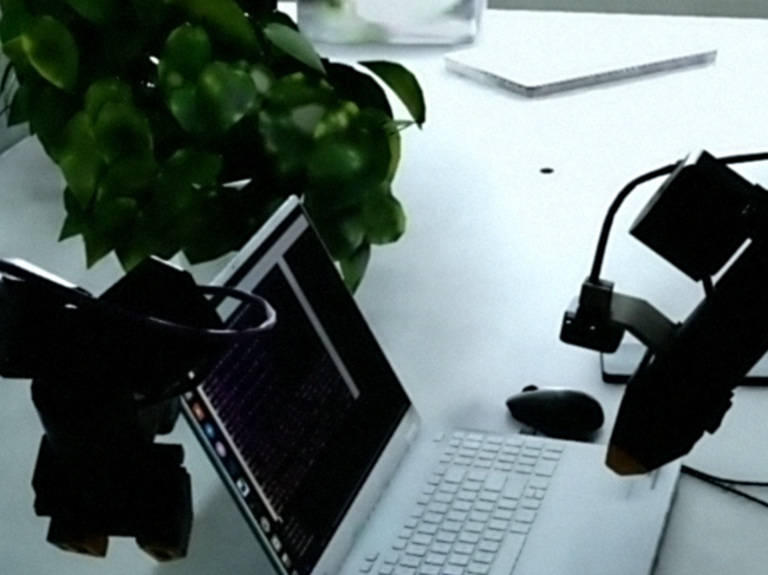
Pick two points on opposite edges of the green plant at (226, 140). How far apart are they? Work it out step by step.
Actual size ≈ 34.6 cm
Endpoints: (66, 112), (396, 171)
Size in pixels = √((396 - 66)² + (171 - 112)²) = 335 px
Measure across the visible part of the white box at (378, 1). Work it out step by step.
Actual size ≈ 31.9 cm
Endpoints: (295, 1), (486, 1)
Size in pixels = 486 - 295 = 191 px
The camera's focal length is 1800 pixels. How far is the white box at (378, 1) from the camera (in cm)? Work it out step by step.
Distance from the camera = focal length × actual size / size in pixels = 1800 × 31.9 / 191 = 300.6 cm
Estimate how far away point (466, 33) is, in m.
2.964
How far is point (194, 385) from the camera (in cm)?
113.5
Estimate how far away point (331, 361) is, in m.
1.547
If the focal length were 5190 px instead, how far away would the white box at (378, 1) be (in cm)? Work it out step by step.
Distance from the camera = focal length × actual size / size in pixels = 5190 × 31.9 / 191 = 866.8 cm
